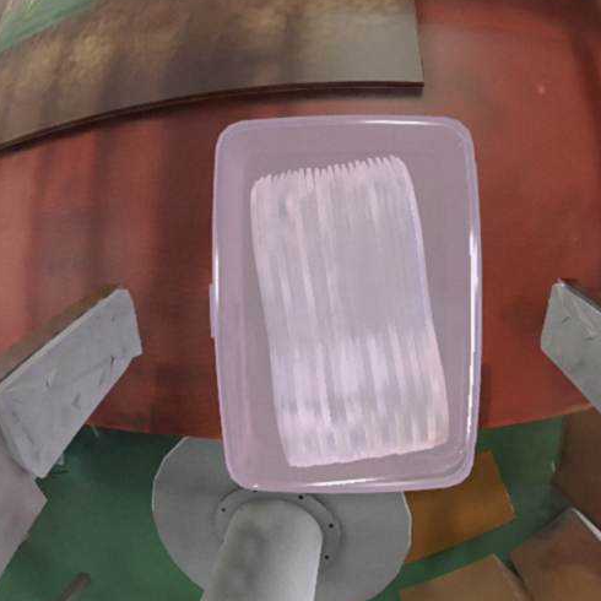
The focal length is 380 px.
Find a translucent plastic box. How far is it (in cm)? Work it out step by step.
Location: (312, 201)
Edge pixels: (210, 304), (482, 304)
Apparent size = 482 - 210 = 272 px
Real size ≈ 5.8 cm
Depth = focal length * real size / apparent size = 380 * 5.8 / 272 = 8.1 cm
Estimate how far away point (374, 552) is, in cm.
62.1
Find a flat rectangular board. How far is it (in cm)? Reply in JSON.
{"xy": [304, 1], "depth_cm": 10.0}
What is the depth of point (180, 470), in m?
0.619
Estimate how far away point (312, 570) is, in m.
0.481
